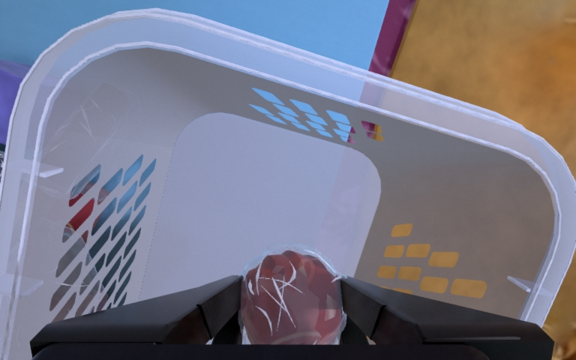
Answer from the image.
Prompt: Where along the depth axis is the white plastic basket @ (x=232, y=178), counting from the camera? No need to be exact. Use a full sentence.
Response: The white plastic basket @ (x=232, y=178) appears at a camera distance of 24 cm.

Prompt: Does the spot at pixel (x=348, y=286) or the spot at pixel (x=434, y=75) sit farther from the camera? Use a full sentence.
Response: In terms of distance to the camera, between the spot at pixel (x=348, y=286) and the spot at pixel (x=434, y=75) the larger belongs to the spot at pixel (x=434, y=75).

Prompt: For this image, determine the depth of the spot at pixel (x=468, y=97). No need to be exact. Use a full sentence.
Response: Seen from the camera, the spot at pixel (x=468, y=97) lies at a depth of 49 cm.

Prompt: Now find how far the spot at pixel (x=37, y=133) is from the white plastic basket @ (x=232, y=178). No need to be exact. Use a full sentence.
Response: The spot at pixel (x=37, y=133) lies at a distance from the white plastic basket @ (x=232, y=178) of about 14 cm.

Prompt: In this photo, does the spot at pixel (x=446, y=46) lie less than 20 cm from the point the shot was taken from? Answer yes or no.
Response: no

